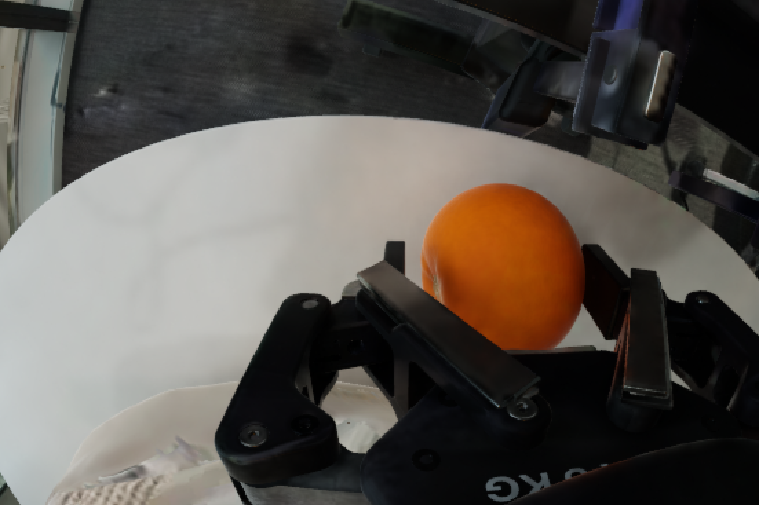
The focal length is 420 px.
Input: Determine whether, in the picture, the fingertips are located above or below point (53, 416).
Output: above
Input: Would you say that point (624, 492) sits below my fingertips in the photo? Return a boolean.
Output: true
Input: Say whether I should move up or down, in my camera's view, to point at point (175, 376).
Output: down
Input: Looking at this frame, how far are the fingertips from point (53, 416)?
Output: 38.3 cm
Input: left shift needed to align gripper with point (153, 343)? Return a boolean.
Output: true
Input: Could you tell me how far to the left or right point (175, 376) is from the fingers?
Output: left: 18.4 cm
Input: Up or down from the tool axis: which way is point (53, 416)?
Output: down
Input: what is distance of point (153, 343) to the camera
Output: 22.2 cm
